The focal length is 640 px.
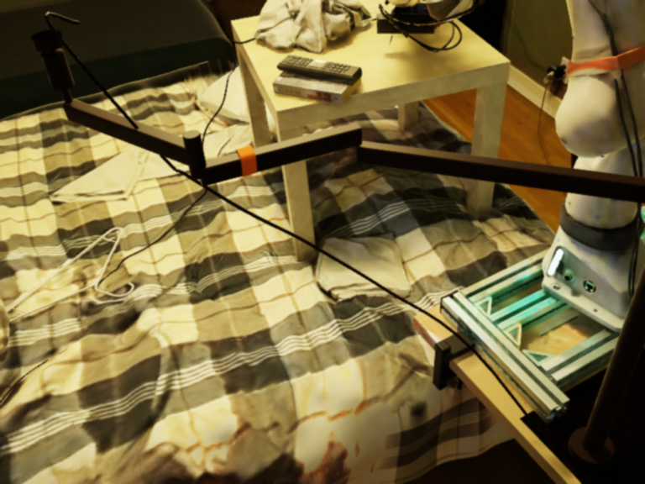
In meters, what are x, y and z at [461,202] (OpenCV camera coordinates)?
(0.379, -0.106, 1.731)

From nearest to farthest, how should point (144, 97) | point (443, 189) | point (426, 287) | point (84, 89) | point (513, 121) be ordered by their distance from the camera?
point (426, 287), point (443, 189), point (144, 97), point (84, 89), point (513, 121)

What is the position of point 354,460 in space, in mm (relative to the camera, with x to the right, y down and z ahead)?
(69, 467, 1362)

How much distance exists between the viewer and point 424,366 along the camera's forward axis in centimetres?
135.1

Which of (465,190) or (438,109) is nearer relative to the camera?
(465,190)

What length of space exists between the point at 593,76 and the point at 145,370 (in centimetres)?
98.9

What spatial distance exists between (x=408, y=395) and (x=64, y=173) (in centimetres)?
127.8

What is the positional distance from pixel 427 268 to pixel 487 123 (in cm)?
38.1

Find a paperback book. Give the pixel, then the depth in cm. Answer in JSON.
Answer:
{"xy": [322, 94], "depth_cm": 134.8}

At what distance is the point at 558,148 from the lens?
3079mm

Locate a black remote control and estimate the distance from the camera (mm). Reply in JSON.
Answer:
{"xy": [351, 77], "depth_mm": 1333}

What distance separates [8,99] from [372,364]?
2.148 meters

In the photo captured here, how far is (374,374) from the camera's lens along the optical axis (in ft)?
4.417

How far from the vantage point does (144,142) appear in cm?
68.1

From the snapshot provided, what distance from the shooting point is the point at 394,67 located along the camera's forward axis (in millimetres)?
1459

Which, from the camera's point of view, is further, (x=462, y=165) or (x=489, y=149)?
(x=489, y=149)

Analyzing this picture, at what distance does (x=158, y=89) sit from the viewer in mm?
2202

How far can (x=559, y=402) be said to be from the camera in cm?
95.7

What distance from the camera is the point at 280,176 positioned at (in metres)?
1.938
